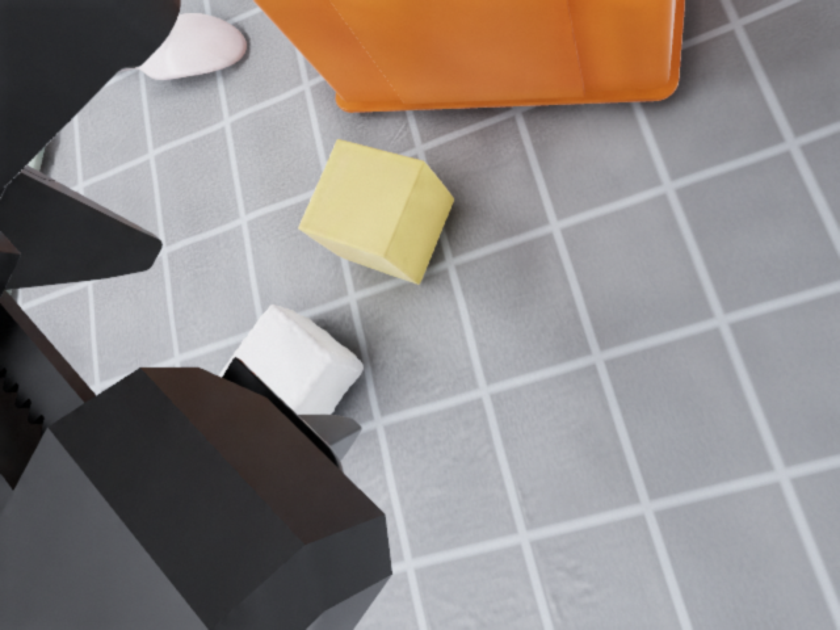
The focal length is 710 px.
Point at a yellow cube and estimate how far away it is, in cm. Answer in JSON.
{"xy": [397, 221], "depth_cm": 22.4}
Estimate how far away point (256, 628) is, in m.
0.08
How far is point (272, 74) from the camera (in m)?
0.30
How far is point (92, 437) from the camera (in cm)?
8.6
